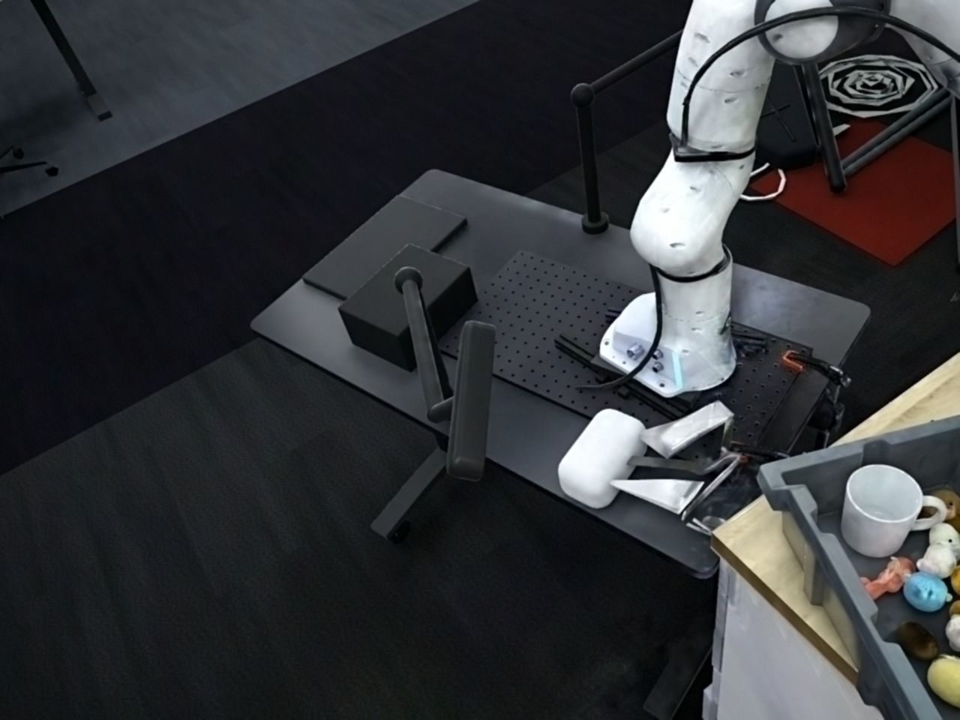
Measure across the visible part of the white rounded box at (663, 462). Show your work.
Actual size ~ 26.7 cm
Edge pixels: (558, 471), (740, 457)
Apparent size = sqrt((740 - 558)**2 + (471 - 457)**2) = 183 px
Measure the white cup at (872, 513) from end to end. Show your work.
Actual size ~ 10.7 cm
Edge pixels: (842, 533), (917, 484)
Apparent size = sqrt((917 - 842)**2 + (533 - 484)**2) = 90 px
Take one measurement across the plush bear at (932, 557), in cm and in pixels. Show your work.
Actual size ~ 10.5 cm
Edge pixels: (923, 610), (939, 523)
Apparent size = sqrt((939 - 923)**2 + (610 - 523)**2) = 88 px
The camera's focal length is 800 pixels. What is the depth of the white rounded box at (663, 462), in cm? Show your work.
Distance from the camera = focal length * actual size / apparent size = 800 * 26.7 / 183 = 116.7 cm
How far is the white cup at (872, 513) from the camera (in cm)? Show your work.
Distance from the camera = focal length * actual size / apparent size = 800 * 10.7 / 90 = 95.1 cm
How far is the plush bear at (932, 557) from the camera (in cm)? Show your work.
Distance from the camera = focal length * actual size / apparent size = 800 * 10.5 / 88 = 95.5 cm
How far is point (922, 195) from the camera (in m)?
2.705
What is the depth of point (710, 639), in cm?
171.5
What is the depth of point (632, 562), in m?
1.990
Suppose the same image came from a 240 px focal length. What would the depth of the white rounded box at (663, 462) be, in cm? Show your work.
Distance from the camera = focal length * actual size / apparent size = 240 * 26.7 / 183 = 35.0 cm
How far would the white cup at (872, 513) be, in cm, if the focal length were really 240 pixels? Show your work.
Distance from the camera = focal length * actual size / apparent size = 240 * 10.7 / 90 = 28.5 cm
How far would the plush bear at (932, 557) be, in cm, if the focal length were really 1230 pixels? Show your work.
Distance from the camera = focal length * actual size / apparent size = 1230 * 10.5 / 88 = 146.8 cm
